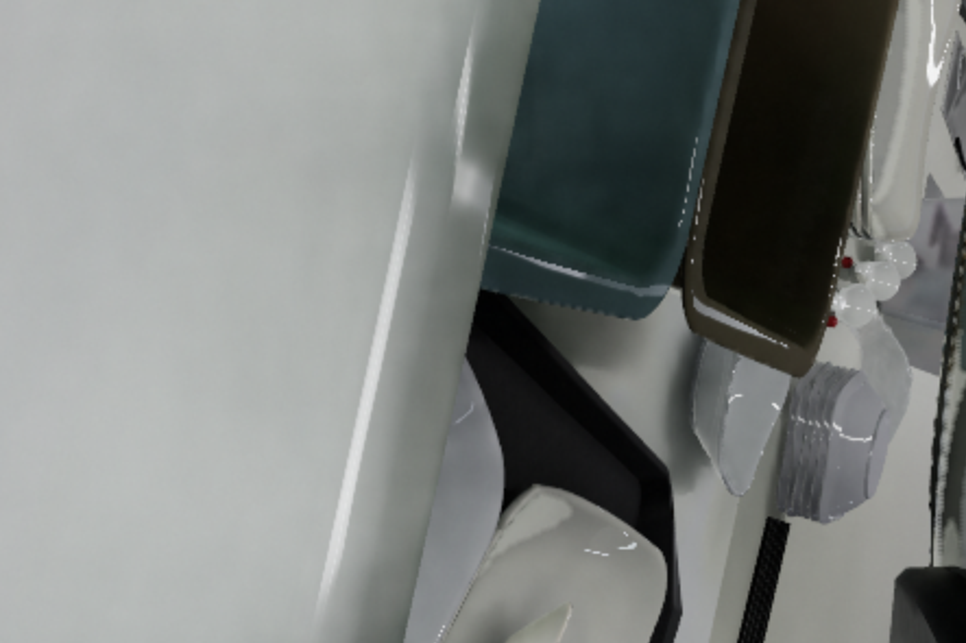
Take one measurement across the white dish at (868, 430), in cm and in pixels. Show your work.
True size ≈ 11.2 cm
Opposite edges: (847, 511), (867, 376)
Size in the image = √((867 - 847)² + (511 - 376)²) = 136 px
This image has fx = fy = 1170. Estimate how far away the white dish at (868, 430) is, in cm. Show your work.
Depth = focal length × true size / size in the image = 1170 × 11.2 / 136 = 96.4 cm
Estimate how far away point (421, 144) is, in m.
0.130
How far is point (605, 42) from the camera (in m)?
0.380
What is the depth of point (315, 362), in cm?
13.2
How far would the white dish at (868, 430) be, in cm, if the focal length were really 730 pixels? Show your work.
Depth = focal length × true size / size in the image = 730 × 11.2 / 136 = 60.1 cm
